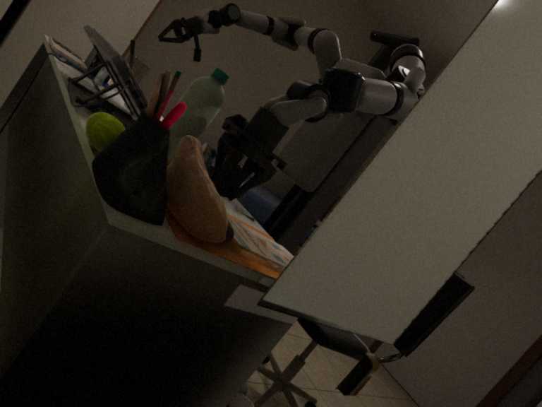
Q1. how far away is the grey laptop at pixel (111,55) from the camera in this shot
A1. 66.5 centimetres

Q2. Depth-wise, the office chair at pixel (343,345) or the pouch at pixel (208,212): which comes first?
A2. the pouch

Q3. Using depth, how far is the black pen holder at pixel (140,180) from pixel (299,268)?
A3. 27.7 centimetres

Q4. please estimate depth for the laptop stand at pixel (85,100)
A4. 73.4 centimetres

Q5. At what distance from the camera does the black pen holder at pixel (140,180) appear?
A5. 44.8 centimetres

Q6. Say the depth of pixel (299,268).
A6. 59.2 centimetres

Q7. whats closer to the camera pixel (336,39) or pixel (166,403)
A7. pixel (166,403)

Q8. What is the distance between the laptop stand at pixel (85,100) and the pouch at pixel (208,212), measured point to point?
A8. 44.5 centimetres

